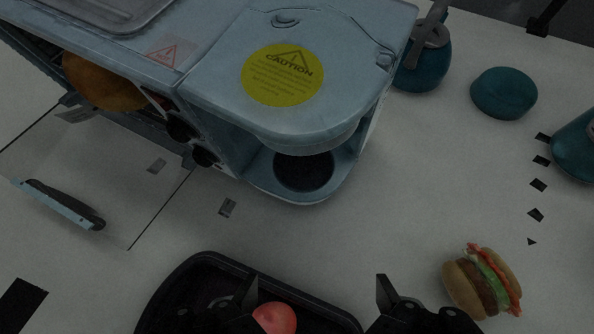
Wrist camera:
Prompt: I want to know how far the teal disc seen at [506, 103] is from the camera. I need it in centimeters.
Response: 37.8 cm

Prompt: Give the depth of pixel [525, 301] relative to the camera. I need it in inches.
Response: 10.9 in

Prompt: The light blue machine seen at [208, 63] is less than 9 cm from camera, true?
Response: no

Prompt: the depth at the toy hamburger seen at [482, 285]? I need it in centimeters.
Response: 23.1 cm

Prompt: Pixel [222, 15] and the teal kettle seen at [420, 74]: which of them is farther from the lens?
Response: the teal kettle seen at [420, 74]

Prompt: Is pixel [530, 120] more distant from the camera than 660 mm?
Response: no

